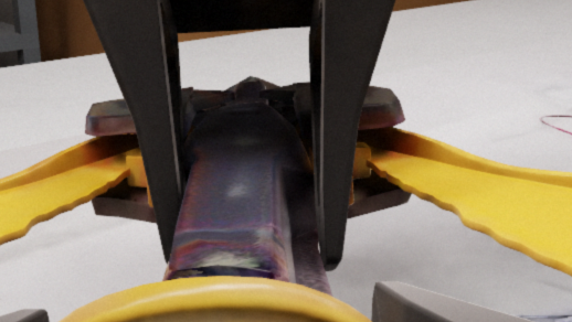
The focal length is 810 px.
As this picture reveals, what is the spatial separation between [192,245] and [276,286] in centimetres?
8.3

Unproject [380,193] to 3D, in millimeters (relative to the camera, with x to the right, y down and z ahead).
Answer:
(28, 9, 239)

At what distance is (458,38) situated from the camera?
1033 mm

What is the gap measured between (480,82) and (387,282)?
2.411ft

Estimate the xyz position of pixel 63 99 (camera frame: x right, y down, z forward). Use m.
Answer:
(-0.212, -0.058, 0.757)

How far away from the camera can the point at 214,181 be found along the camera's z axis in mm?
179

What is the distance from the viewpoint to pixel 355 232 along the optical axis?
1.457 ft

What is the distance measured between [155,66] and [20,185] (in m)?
0.075

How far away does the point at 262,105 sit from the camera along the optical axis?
0.246m

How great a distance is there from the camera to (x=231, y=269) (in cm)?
13.4

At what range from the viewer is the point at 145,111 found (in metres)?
0.173

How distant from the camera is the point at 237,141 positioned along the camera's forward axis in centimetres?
21.4

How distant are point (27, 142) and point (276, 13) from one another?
0.442 m

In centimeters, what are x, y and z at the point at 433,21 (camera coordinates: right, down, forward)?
(21.4, -20.3, 117.5)

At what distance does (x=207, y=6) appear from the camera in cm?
21.9

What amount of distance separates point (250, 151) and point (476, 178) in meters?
0.063

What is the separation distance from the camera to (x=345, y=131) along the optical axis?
0.178m

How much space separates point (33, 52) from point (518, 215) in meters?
1.477
